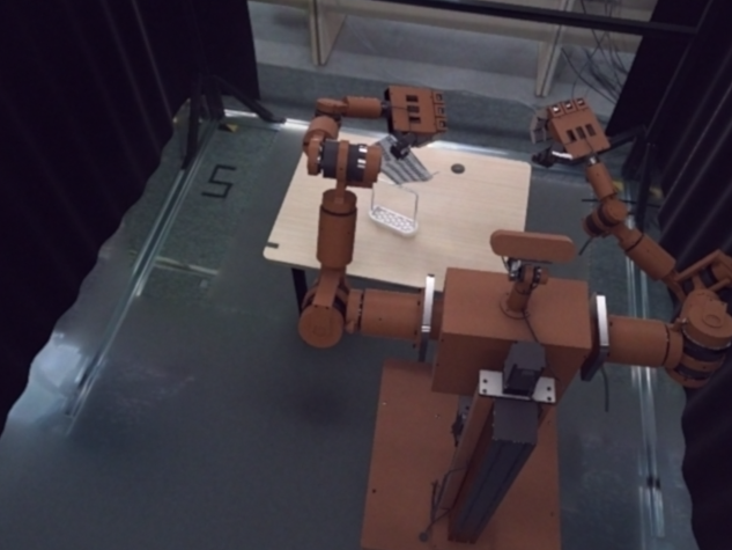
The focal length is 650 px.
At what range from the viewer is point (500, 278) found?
1370 mm

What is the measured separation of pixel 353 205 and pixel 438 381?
0.46 metres

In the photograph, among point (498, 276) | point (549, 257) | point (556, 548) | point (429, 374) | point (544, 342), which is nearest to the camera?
point (549, 257)

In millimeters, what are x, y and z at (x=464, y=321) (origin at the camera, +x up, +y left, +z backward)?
(-94, -199, -1313)

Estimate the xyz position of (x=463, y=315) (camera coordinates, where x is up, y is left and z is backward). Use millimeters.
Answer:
(-83, -198, -1320)

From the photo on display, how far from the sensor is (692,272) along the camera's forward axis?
1627mm

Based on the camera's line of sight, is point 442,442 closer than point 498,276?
No

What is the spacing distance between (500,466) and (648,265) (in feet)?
2.33

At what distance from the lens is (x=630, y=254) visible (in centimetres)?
166.9

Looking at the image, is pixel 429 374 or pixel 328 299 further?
pixel 429 374

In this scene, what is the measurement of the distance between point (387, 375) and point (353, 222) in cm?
94.4

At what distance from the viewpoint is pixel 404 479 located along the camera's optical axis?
2.00 meters

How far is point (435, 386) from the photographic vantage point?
1514 millimetres

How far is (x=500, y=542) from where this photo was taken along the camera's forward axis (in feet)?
6.21

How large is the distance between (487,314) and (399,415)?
0.89 metres

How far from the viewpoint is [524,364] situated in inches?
44.30

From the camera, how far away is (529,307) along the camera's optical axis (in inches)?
52.05
